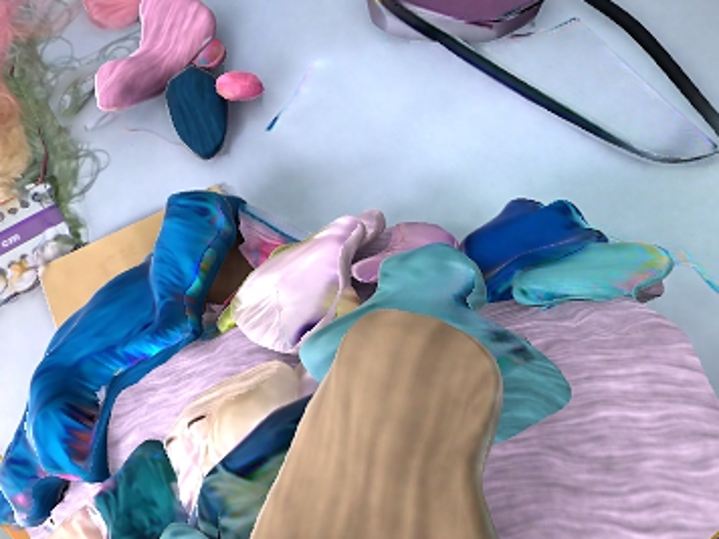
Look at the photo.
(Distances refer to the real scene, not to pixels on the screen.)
Between the spot at pixel (568, 344) and the spot at pixel (419, 481), how far is it? 144 millimeters
Looking at this photo, what's the depth of the spot at pixel (419, 481)? 144 millimeters
Camera-to-spot at pixel (61, 309) range? 505 millimeters
Of the spot at pixel (340, 501) and the spot at pixel (126, 156), is the latter farther from the camera? Reply YES or NO. YES
Compute the depth of the spot at pixel (5, 160) in camera coordinates. 556 millimeters
